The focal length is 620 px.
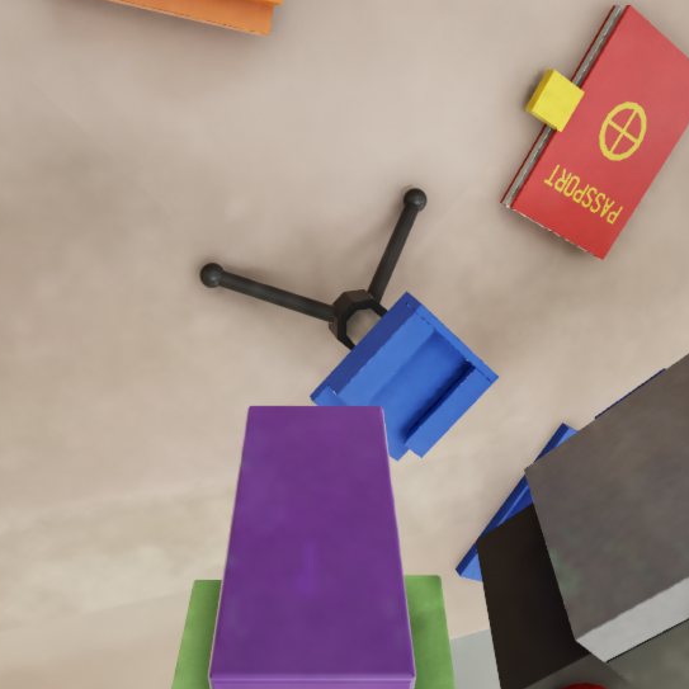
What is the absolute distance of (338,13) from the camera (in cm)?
29.3

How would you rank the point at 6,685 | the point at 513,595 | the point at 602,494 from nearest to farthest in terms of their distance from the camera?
the point at 602,494 < the point at 513,595 < the point at 6,685

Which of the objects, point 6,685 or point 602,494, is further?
point 6,685

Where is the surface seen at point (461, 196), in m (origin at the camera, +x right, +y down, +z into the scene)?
(0.069, -0.089, 0.365)

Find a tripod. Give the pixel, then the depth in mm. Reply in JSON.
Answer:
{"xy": [413, 348], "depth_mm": 253}

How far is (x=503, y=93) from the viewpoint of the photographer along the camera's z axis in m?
0.34

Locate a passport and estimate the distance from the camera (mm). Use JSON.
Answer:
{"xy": [584, 179], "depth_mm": 375}

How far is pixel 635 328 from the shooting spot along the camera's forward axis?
47.1 centimetres

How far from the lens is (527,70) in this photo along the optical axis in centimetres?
34.3

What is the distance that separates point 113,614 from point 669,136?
471 millimetres

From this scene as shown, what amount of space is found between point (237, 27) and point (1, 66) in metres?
0.10

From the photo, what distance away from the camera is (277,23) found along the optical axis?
0.28 meters

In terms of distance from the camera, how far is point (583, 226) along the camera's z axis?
1.283 feet

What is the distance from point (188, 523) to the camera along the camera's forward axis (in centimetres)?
40.2

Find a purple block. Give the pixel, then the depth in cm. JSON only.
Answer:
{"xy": [330, 626], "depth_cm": 8.4}

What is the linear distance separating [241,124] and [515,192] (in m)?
0.17

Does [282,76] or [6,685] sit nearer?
[282,76]

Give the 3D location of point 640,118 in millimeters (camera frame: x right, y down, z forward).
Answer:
(178, -137, 370)

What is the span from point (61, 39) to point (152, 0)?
0.164 feet

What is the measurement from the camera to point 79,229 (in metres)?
0.30
